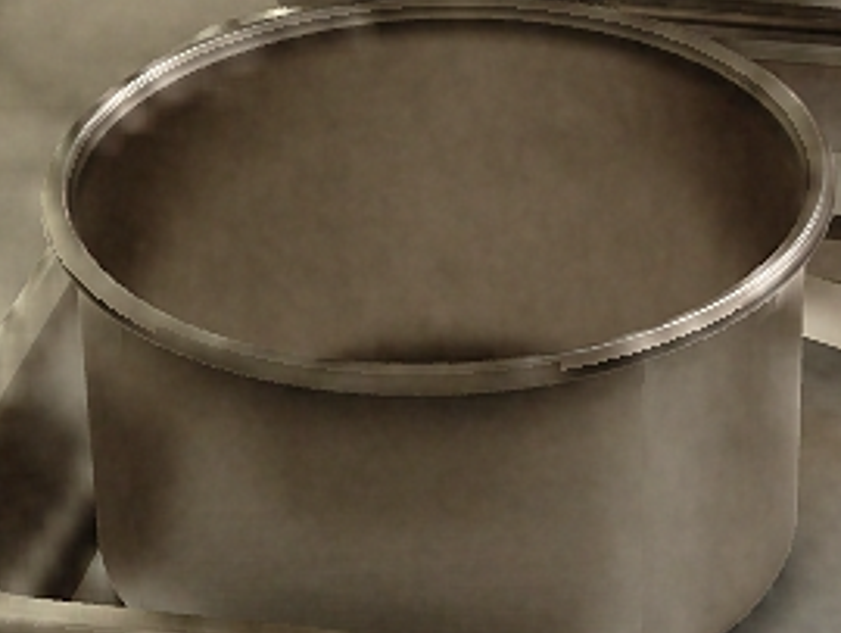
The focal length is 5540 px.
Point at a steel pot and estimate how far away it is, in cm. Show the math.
Location: (593, 322)
Edge pixels: (68, 275), (799, 352)
Apparent size = sqrt((799 - 68)^2 + (352 - 275)^2) = 735 px
Actual size: about 16.1 cm
Depth = focal length * actual size / apparent size = 5540 * 16.1 / 735 = 121.4 cm
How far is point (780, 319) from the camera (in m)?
1.215
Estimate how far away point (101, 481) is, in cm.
124.6
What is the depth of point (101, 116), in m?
1.263
